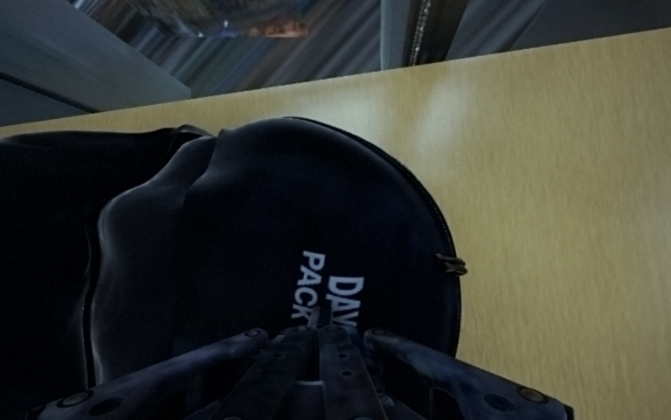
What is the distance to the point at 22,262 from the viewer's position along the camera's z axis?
7.68 inches

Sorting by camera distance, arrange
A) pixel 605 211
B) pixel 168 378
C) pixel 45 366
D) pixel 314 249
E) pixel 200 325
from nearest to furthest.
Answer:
pixel 168 378 → pixel 314 249 → pixel 200 325 → pixel 45 366 → pixel 605 211

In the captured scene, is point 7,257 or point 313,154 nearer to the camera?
point 313,154

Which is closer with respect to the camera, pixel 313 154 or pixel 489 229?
pixel 313 154

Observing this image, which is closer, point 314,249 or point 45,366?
point 314,249

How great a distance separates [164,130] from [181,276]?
0.592 feet

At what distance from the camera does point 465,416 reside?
0.063 meters

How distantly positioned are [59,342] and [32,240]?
0.301 feet

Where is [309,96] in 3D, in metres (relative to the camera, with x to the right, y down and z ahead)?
(-0.034, -0.148, 0.329)

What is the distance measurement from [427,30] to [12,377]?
52.4cm

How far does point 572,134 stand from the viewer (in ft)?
0.900

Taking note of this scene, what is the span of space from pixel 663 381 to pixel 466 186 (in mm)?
265

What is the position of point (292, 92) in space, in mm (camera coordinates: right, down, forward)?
(-57, -156, 333)

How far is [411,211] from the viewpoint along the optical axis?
0.157 m

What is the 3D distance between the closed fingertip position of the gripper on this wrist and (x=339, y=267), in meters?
0.035

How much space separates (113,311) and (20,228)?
0.329ft

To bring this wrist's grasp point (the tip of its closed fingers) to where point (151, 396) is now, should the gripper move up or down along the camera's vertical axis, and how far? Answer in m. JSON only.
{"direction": "up", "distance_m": 0.016}

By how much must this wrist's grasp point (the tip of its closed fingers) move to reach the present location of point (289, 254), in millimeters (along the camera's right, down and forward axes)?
(-19, -40, 1)

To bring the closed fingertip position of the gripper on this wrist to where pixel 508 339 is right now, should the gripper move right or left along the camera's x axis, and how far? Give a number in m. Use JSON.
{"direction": "right", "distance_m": 0.195}

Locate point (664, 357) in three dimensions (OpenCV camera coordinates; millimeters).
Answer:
(326, 146, 249)

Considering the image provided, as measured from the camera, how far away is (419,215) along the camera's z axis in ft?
0.522

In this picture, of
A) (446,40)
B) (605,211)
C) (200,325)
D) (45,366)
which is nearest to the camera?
(200,325)

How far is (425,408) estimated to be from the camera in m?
0.078

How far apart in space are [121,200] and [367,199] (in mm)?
188

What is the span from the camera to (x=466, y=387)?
0.212ft

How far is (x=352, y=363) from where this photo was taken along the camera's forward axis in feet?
0.227

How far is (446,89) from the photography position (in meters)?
0.300
